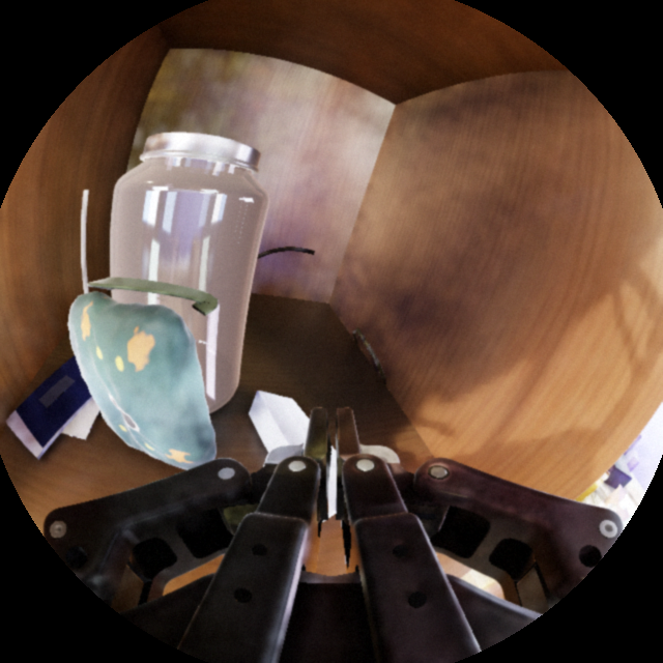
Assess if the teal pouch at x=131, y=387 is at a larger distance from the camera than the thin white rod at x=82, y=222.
Nope
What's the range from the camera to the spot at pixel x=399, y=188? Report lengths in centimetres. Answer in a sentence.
The spot at pixel x=399, y=188 has a depth from the camera of 24.5 cm.
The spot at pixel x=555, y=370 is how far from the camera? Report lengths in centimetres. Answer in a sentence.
In this image, the depth of the spot at pixel x=555, y=370 is roughly 9.7 cm.
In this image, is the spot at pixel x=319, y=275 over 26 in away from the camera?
Nope
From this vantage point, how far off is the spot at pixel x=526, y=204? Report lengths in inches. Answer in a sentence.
The camera sees the spot at pixel x=526, y=204 at a depth of 4.4 in.
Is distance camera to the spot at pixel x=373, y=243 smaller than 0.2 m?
Nope
